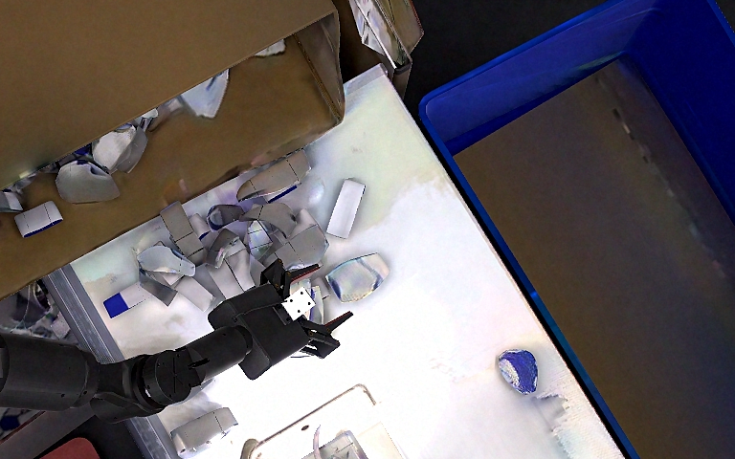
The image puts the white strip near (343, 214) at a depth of 1.68 m.
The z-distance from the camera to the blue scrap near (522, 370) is 1.66 m.
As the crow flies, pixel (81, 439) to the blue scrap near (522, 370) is 1.05 m.
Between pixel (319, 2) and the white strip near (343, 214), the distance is 0.45 m.
